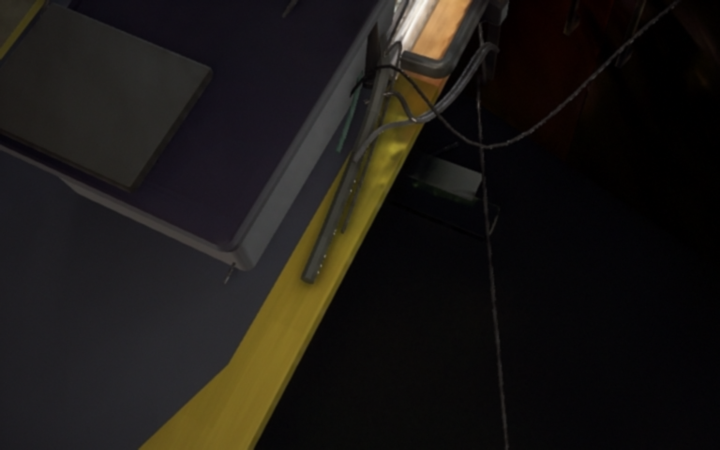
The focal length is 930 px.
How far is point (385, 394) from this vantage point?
1945 millimetres

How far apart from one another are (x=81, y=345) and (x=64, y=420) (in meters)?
0.093

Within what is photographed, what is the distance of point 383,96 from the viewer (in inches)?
48.20

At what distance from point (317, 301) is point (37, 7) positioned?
2.079ft

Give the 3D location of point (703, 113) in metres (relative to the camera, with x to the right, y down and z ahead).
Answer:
(0.594, -0.192, 1.602)

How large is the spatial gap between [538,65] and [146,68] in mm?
1014

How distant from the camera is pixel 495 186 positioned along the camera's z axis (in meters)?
2.133

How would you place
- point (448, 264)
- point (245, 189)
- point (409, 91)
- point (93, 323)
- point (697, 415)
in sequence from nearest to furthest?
point (245, 189)
point (93, 323)
point (409, 91)
point (697, 415)
point (448, 264)

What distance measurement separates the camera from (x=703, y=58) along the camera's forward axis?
1498 millimetres

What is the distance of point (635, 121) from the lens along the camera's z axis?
175.9 cm

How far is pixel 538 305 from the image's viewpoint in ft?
6.587

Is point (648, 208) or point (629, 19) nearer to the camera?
point (629, 19)

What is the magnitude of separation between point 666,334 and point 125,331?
1251 mm

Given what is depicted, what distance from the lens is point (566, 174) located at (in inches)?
84.04

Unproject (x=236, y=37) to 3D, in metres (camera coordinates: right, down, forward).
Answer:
(-0.143, -0.217, 1.077)

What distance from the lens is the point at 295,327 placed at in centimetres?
113.4

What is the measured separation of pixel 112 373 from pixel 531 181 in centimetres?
125.7

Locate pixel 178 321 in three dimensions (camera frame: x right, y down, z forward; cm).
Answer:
(-22.4, 11.9, 114.7)

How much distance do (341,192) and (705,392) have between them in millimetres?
1101

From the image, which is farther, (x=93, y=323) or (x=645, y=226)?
(x=645, y=226)

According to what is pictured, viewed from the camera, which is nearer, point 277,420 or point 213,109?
point 213,109

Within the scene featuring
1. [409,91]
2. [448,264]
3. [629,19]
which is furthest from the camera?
[448,264]

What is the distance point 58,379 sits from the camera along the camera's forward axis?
112.4 centimetres
